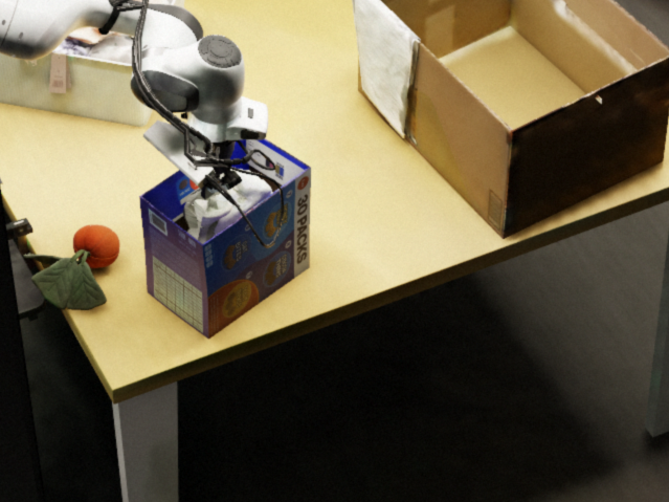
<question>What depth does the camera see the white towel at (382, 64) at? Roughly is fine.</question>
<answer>Around 4.5 m.</answer>
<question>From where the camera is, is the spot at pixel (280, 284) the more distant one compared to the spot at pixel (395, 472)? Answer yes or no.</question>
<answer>No.</answer>
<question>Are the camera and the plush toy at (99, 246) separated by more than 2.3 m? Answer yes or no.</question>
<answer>Yes.</answer>
